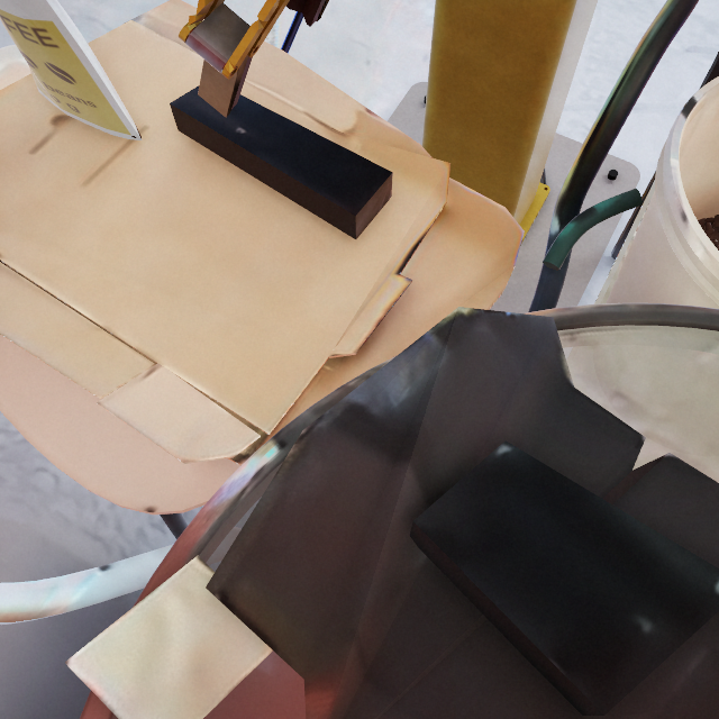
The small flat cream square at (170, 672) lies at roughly 35.3 cm from the camera.
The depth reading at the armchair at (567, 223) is 71.0 cm.
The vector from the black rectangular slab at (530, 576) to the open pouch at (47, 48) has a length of 51.8 cm.
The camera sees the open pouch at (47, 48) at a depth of 57.9 cm.
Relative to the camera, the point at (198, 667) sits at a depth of 35.4 cm.
